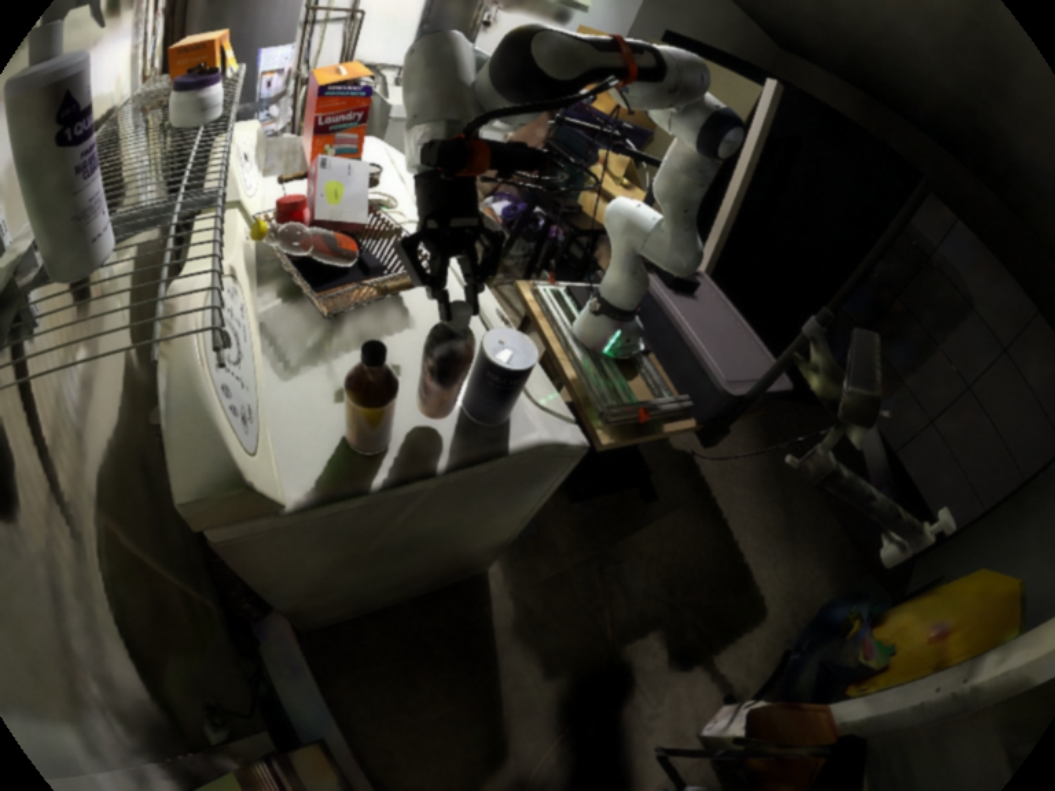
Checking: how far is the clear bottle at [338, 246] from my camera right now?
Approx. 718 mm
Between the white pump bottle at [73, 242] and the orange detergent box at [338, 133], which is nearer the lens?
The white pump bottle
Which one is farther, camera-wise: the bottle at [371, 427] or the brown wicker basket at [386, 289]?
The brown wicker basket
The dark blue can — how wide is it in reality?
Approx. 80 mm
